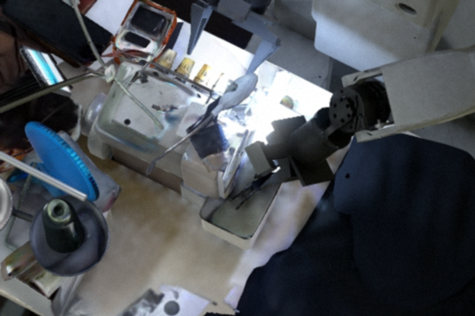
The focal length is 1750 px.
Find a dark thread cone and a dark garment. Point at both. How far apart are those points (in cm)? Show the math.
Dark thread cone: pixel (59, 212), depth ≈ 224.0 cm
Dark garment: pixel (396, 200), depth ≈ 256.6 cm
Gap across the image ≈ 45.7 cm
Depth gap = 256.6 - 224.0 = 32.6 cm
Total distance = √(gap across the image² + depth gap²) = √(45.7² + 32.6²) = 56.1 cm
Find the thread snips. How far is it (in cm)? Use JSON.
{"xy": [257, 184], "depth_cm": 250.5}
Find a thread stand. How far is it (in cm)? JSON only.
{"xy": [59, 267], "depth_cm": 230.8}
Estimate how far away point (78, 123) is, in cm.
253.2
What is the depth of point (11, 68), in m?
2.588
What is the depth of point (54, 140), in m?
2.274
